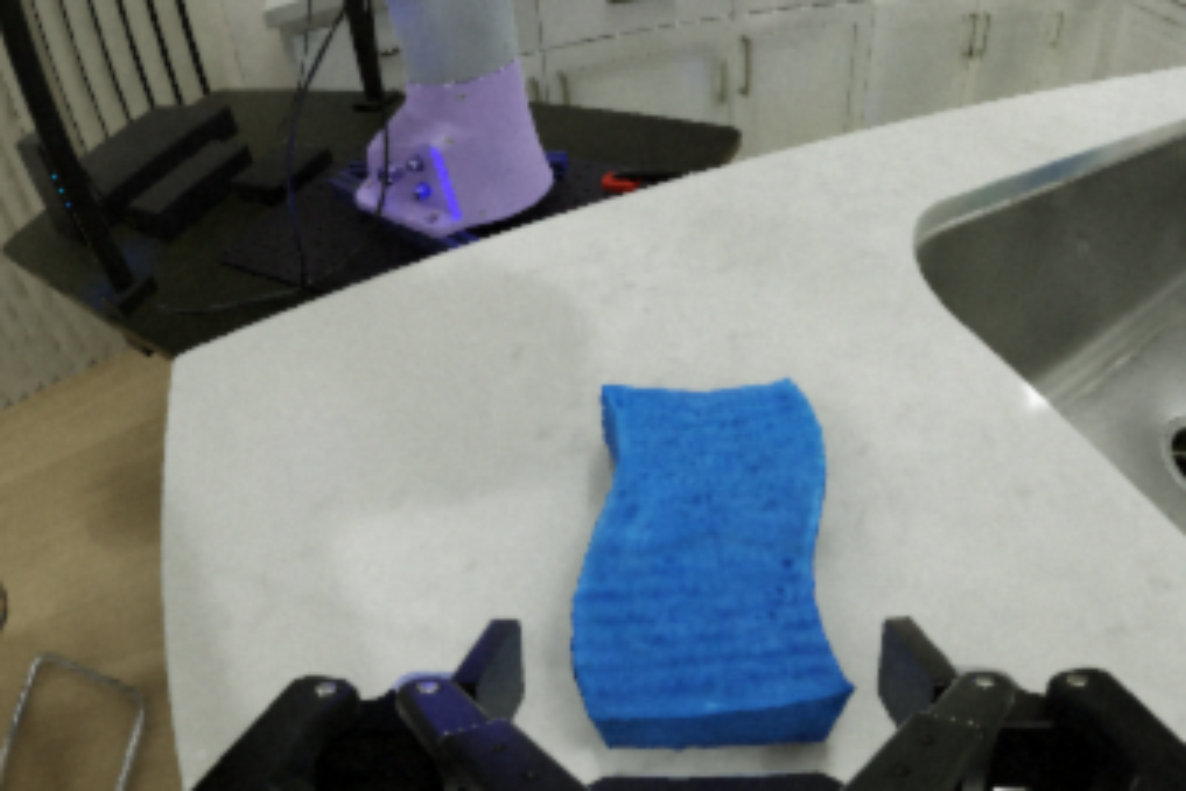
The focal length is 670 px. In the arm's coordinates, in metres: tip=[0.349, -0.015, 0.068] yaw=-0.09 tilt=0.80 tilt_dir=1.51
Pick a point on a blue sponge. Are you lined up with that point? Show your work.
Blue sponge: at (732, 558)
Going straight down, the gripper lands at: (699, 670)
Offset right in the picture ≈ 0.010 m
Offset up in the picture ≈ 0.024 m
Picture right, in the arm's axes = (cos(yaw), sin(yaw)) = (cos(-0.09), sin(-0.09)) = (0.996, -0.090)
Picture up, in the arm's axes = (-sin(yaw), cos(yaw)) = (0.090, 0.996)
Move = offset right × picture right + offset up × picture up = 0.010 × (0.996, -0.090) + 0.024 × (0.090, 0.996) = (0.012, 0.023) m
Goal = tip + move = (0.349, -0.015) + (0.012, 0.023) = (0.361, 0.008) m
Length of the move = √(0.012² + 0.023²) = 0.026 m
Lined up (within 0.02 m)? 0.026 ≥ 0.02, so no
